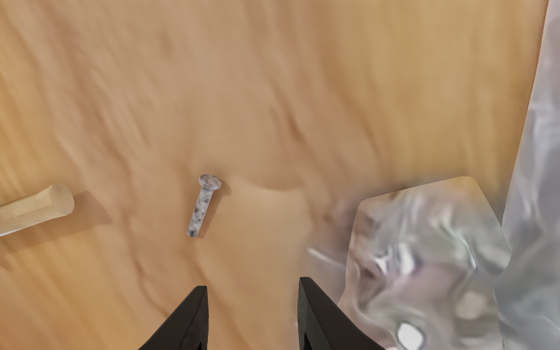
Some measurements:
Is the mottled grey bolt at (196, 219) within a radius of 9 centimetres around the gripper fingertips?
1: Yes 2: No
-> 1: Yes
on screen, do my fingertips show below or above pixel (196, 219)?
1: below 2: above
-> 1: below
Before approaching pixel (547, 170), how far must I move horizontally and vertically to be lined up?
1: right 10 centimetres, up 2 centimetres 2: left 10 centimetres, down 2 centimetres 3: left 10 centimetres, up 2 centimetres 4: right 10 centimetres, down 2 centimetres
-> 1: right 10 centimetres, up 2 centimetres
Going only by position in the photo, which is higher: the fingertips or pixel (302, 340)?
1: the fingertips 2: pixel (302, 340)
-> 1: the fingertips
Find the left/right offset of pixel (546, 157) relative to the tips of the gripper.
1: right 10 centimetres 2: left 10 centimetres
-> 1: right 10 centimetres
